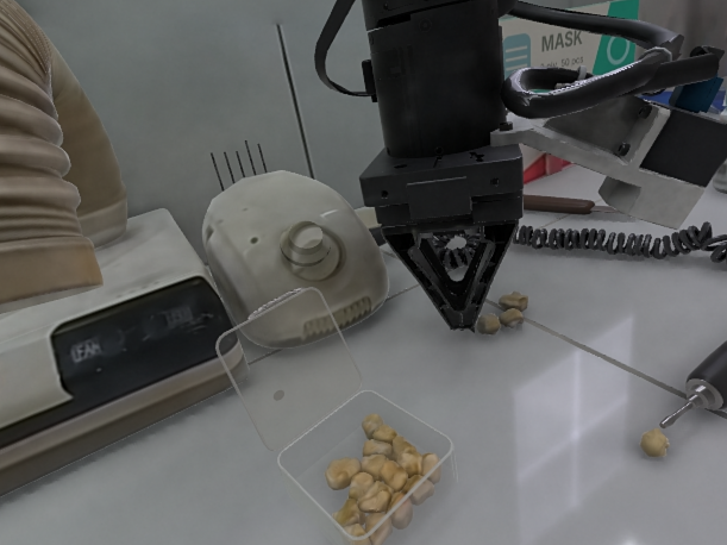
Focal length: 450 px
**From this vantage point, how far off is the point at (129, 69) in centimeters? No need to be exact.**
36 centimeters

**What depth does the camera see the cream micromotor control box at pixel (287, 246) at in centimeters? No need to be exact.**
27 centimeters

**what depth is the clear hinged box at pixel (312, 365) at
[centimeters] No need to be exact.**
20 centimeters

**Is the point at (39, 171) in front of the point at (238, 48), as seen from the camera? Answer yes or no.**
Yes

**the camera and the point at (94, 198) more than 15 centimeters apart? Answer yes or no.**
Yes

